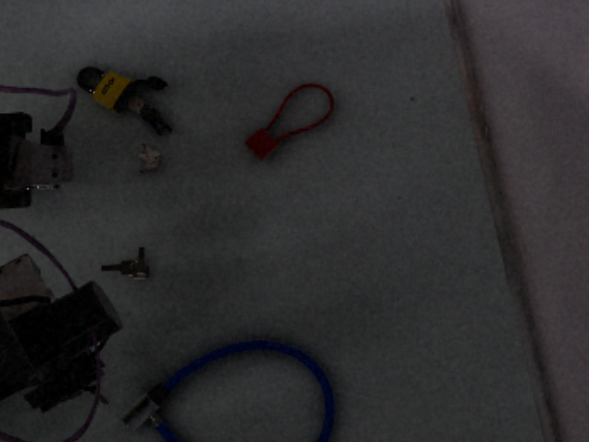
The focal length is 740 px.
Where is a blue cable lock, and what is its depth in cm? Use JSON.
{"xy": [158, 393], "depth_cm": 90.8}
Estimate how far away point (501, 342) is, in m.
1.013
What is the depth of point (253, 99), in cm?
103.0
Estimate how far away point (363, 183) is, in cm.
102.9
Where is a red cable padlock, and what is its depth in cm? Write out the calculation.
Pixel: (258, 141)
Edges: (257, 157), (326, 88)
Apparent span = sqrt((326 - 257)^2 + (157 - 88)^2) = 98 px
True span ≈ 14.0 cm
Distance = focal length * true span / apparent span = 740 * 14.0 / 98 = 105.7 cm
